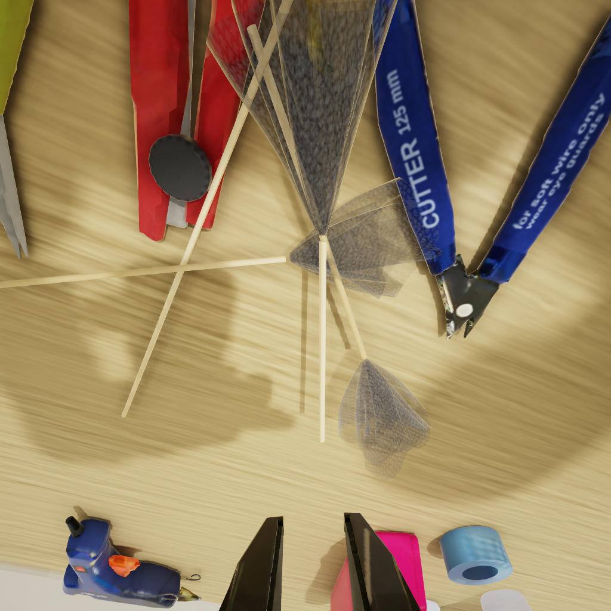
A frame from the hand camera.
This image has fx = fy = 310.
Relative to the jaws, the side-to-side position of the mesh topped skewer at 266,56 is 13 millimeters left.
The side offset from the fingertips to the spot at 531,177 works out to 84 millimeters right.
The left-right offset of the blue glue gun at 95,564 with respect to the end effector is 196 millimeters left.
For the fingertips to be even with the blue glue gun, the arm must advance 141 millimeters.
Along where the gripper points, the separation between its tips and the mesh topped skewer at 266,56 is 24 millimeters.
